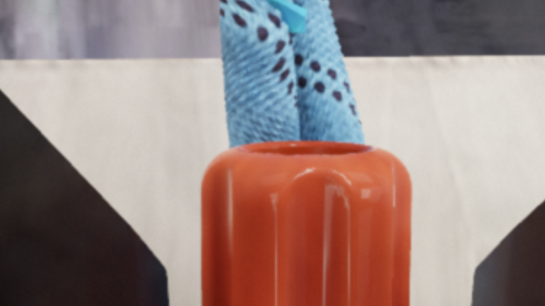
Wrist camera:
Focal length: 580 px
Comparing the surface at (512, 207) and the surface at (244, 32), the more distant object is the surface at (512, 207).
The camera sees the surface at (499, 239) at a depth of 0.190 m.
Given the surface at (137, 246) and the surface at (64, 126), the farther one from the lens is the surface at (64, 126).
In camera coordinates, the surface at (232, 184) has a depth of 0.071 m.
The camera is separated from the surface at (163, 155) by 0.172 m.
